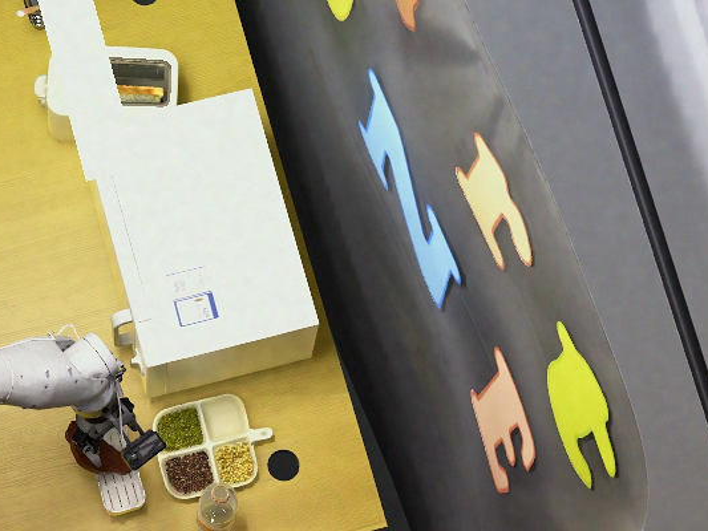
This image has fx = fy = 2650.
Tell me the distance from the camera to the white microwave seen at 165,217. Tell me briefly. I'd say 4.40 metres.
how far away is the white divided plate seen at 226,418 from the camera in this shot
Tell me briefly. The depth is 4.57 metres.
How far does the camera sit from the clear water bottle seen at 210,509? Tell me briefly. 4.35 metres from the camera.
